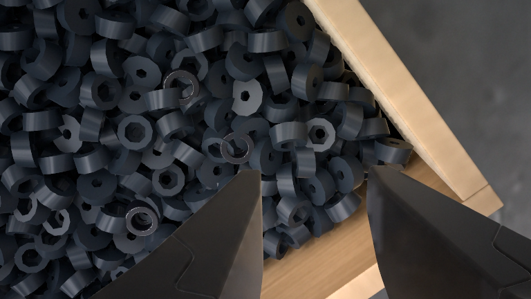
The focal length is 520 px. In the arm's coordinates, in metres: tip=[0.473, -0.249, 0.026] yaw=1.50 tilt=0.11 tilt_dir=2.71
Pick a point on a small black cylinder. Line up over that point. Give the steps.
Small black cylinder: at (169, 74)
Going straight down, the gripper lands at: (279, 91)
Gap right in the picture ≈ -0.042 m
Gap up in the picture ≈ 0.009 m
Picture right, in the arm's axes = (cos(yaw), sin(yaw)) = (cos(1.50), sin(1.50)) = (0.071, 0.997)
Picture up, in the arm's axes = (-sin(yaw), cos(yaw)) = (-0.997, 0.071)
Move = gap right × picture right + gap up × picture up = -0.042 × (0.071, 0.997) + 0.009 × (-0.997, 0.071) = (-0.012, -0.041) m
Target = tip + move = (0.473, -0.249) + (-0.012, -0.041) = (0.461, -0.290) m
Distance to move = √((-0.012)² + (-0.041)²) = 0.043 m
Already lined up (within 0.02 m)? 0.043 ≥ 0.02, so no
